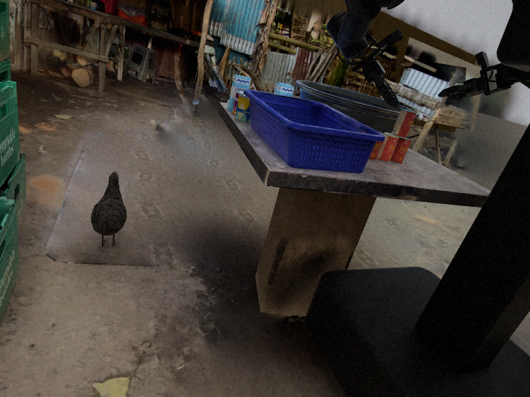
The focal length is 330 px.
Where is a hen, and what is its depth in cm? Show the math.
Location: (108, 216)
Edge pixels: (97, 203), (126, 217)
Size in the image = √((126 - 97)² + (217 - 203)²) = 32 px
Actual size ≈ 13.0 cm
Distance from the camera = focal length · actual size / size in the image = 330 · 13.0 / 32 = 134.1 cm
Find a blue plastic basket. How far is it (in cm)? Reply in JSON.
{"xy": [286, 121], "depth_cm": 78.0}
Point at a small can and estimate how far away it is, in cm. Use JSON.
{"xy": [401, 125], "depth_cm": 108.8}
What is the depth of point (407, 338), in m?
1.036
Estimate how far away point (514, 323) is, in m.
0.920
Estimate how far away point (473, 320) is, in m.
0.916
